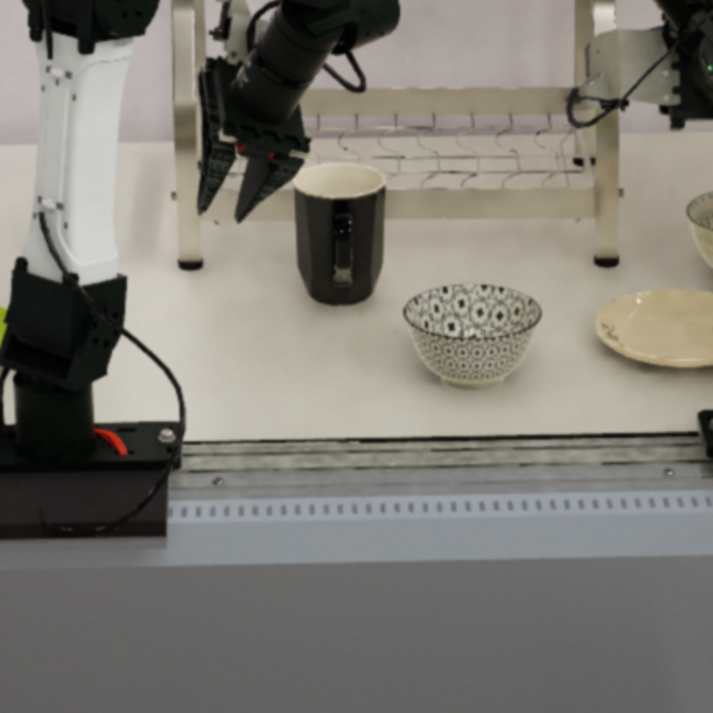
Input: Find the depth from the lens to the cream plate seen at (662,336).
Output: roughly 2.77 m
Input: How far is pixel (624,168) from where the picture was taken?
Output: roughly 3.15 m
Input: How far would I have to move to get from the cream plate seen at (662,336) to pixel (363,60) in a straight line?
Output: roughly 0.61 m
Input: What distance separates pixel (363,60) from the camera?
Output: roughly 3.25 m
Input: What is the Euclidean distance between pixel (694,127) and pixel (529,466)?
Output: roughly 0.84 m
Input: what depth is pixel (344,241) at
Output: roughly 2.76 m
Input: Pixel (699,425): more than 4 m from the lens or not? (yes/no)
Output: no
